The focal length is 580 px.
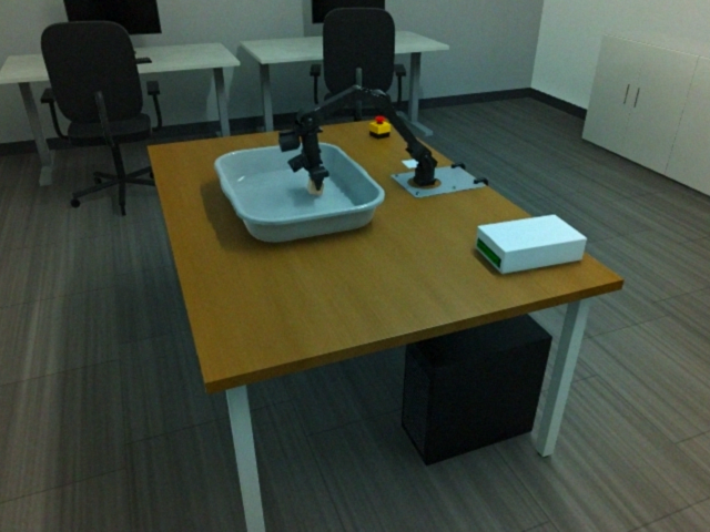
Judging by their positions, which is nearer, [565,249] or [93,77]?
[565,249]

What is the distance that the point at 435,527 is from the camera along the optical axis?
1.768 metres

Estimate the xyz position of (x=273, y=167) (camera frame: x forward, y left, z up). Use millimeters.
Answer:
(2219, 310, 374)

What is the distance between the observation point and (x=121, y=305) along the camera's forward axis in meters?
2.782

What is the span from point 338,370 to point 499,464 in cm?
73.5

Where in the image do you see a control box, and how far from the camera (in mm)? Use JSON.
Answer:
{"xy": [531, 234], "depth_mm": 1658}

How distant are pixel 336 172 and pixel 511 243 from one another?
821 millimetres

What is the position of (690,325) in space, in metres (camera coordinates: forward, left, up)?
(2.639, -1.533, -0.271)

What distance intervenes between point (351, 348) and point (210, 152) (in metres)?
1.425

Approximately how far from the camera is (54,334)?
2591 millimetres

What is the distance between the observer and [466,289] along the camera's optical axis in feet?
5.083

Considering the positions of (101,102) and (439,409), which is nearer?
(439,409)

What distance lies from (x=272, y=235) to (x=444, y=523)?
102.3 cm

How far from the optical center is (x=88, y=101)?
10.815ft

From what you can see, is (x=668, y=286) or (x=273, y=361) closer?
(x=273, y=361)

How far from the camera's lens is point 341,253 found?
1.718 metres

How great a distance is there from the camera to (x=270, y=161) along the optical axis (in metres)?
2.210

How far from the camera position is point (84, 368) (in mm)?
2395
